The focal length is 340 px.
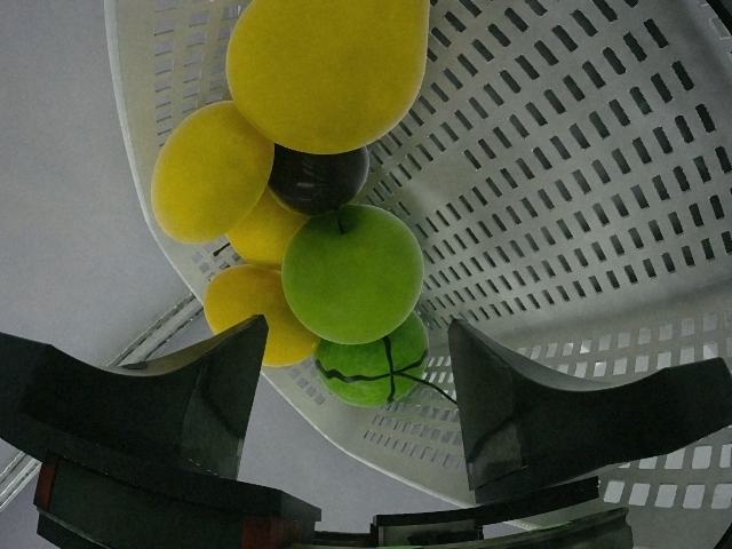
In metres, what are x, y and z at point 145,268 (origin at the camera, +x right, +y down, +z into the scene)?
(-0.220, -0.006, 0.295)

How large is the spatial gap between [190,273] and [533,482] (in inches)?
10.46

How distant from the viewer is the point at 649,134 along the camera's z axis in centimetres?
8.3

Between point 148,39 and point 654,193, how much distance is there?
0.625 ft

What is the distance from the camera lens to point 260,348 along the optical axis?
0.464 feet

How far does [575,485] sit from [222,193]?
14.0 centimetres

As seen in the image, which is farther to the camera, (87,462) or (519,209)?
(519,209)

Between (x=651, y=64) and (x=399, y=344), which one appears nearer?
(x=651, y=64)

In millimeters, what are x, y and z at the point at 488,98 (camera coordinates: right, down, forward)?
(49, -69, 118)

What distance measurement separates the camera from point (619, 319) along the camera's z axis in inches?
5.12

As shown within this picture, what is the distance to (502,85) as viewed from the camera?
0.110m

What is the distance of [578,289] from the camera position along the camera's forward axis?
0.150 meters

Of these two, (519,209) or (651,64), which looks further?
(519,209)

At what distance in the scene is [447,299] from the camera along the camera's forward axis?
21.7cm

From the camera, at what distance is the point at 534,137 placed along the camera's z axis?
4.56 inches

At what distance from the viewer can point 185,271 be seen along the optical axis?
9.93 inches

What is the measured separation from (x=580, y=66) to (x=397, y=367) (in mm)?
186
